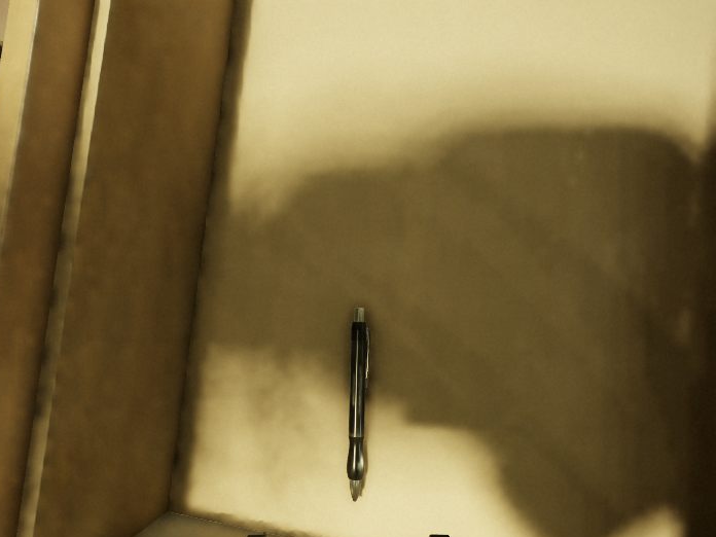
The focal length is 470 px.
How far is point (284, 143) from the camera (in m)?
0.388
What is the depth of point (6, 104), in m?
0.221
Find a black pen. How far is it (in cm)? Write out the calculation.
Pixel: (357, 469)
Edge pixels: (355, 501), (361, 307)
Size in pixels = sqrt((361 - 355)^2 + (501 - 307)^2) = 194 px
Actual size ≈ 14.3 cm
Distance from the camera = focal length * actual size / size in pixels = 470 * 14.3 / 194 = 34.6 cm
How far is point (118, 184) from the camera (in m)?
0.279
